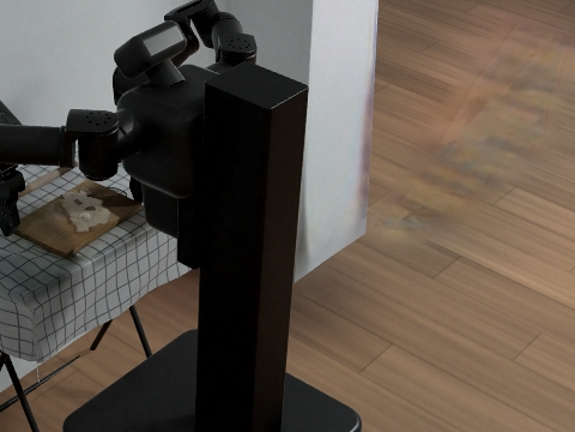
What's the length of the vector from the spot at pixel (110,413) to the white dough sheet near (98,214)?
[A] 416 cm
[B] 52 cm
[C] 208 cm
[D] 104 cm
[B] 52 cm

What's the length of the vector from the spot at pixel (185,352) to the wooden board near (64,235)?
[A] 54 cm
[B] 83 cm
[A] 54 cm

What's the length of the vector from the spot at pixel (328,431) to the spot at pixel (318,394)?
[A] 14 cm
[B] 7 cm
[A] 14 cm

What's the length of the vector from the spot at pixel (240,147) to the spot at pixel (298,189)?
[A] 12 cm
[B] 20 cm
[B] 20 cm

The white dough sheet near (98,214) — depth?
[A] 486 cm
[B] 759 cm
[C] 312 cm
[C] 312 cm

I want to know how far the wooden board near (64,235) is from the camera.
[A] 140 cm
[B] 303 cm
[B] 303 cm

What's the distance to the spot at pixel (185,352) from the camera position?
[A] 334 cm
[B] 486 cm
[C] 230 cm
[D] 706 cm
[A] 334 cm

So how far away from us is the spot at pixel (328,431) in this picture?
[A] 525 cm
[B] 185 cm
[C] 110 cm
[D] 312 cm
[D] 312 cm

